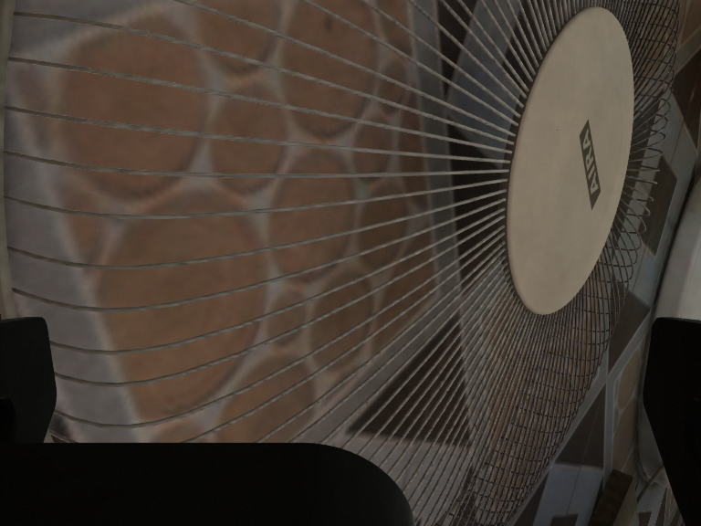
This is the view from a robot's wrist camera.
- In this picture, how far from the camera is the spot at pixel 540,282?
- The depth is 323 millimetres.
- Checking: how far is the spot at pixel 611,81 from my camera right now?
- The depth is 332 millimetres.
- What's the z-distance of the spot at pixel 97,458 from the camera?
- Maybe 41 millimetres.
- Using depth, how far is the spot at pixel 611,81 from the spot at pixel 97,458?
- Estimated: 325 millimetres.
